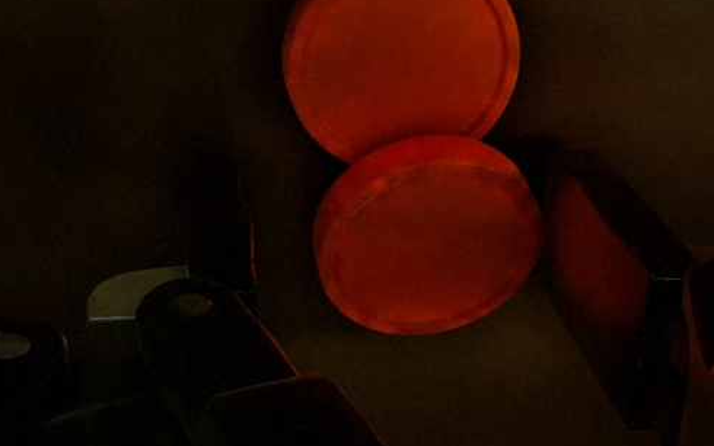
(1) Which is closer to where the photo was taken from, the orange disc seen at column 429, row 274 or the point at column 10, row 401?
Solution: point at column 10, row 401
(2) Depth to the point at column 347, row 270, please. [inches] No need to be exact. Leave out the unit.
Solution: 7
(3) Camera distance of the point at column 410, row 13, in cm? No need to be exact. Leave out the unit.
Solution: 16
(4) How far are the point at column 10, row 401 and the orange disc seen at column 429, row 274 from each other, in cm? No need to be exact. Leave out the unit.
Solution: 8
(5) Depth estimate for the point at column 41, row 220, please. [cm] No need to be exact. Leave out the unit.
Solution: 17
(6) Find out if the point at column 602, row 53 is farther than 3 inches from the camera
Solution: Yep
